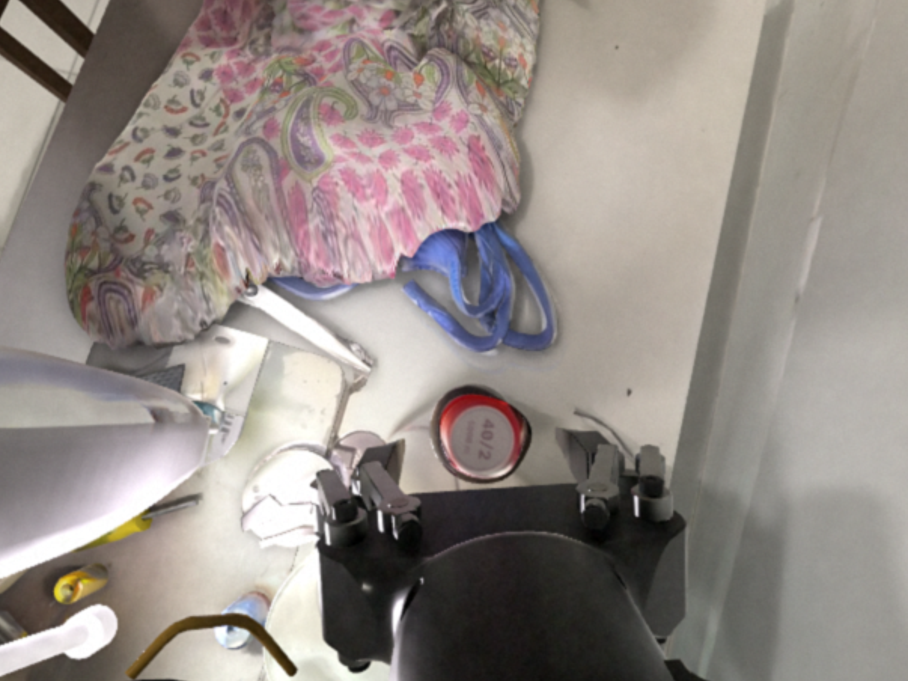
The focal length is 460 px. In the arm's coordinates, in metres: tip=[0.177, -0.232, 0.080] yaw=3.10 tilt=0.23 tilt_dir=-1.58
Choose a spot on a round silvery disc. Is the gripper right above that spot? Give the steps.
Round silvery disc: at (297, 475)
Going straight down, the gripper lands at: (475, 427)
Offset right in the picture ≈ -0.123 m
Offset up in the picture ≈ -0.024 m
Picture right, in the arm's axes = (cos(yaw), sin(yaw)) = (cos(3.10), sin(3.10)) = (-0.999, 0.042)
Picture up, in the arm's axes = (-sin(yaw), cos(yaw)) = (-0.042, -0.999)
Move = offset right × picture right + offset up × picture up = -0.123 × (-0.999, 0.042) + (-0.024) × (-0.042, -0.999) = (0.124, 0.019) m
Target = tip + move = (0.177, -0.232) + (0.124, 0.019) = (0.301, -0.213) m
Length of the move = √(0.124² + 0.019²) = 0.125 m
Lined up (within 0.02 m)? 0.125 ≥ 0.02, so no
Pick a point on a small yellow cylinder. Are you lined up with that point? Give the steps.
Small yellow cylinder: at (77, 580)
Going straight down, the gripper lands at: (475, 427)
Offset right in the picture ≈ -0.251 m
Offset up in the picture ≈ -0.076 m
Picture right, in the arm's axes = (cos(yaw), sin(yaw)) = (cos(3.10), sin(3.10)) = (-0.999, 0.042)
Picture up, in the arm's axes = (-sin(yaw), cos(yaw)) = (-0.042, -0.999)
Move = offset right × picture right + offset up × picture up = -0.251 × (-0.999, 0.042) + (-0.076) × (-0.042, -0.999) = (0.254, 0.065) m
Target = tip + move = (0.177, -0.232) + (0.254, 0.065) = (0.431, -0.167) m
Length of the move = √(0.254² + 0.065²) = 0.262 m
Lined up (within 0.02 m)? 0.262 ≥ 0.02, so no
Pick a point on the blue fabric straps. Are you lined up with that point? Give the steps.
Blue fabric straps: at (496, 291)
Going straight down, the gripper lands at: (475, 427)
Offset right in the picture ≈ 0.019 m
Offset up in the picture ≈ 0.092 m
Picture right, in the arm's axes = (cos(yaw), sin(yaw)) = (cos(3.10), sin(3.10)) = (-0.999, 0.042)
Picture up, in the arm's axes = (-sin(yaw), cos(yaw)) = (-0.042, -0.999)
Move = offset right × picture right + offset up × picture up = 0.019 × (-0.999, 0.042) + 0.092 × (-0.042, -0.999) = (-0.023, -0.091) m
Target = tip + move = (0.177, -0.232) + (-0.023, -0.091) = (0.154, -0.323) m
Length of the move = √((-0.023)² + (-0.091)²) = 0.094 m
Lined up (within 0.02 m)? 0.094 ≥ 0.02, so no
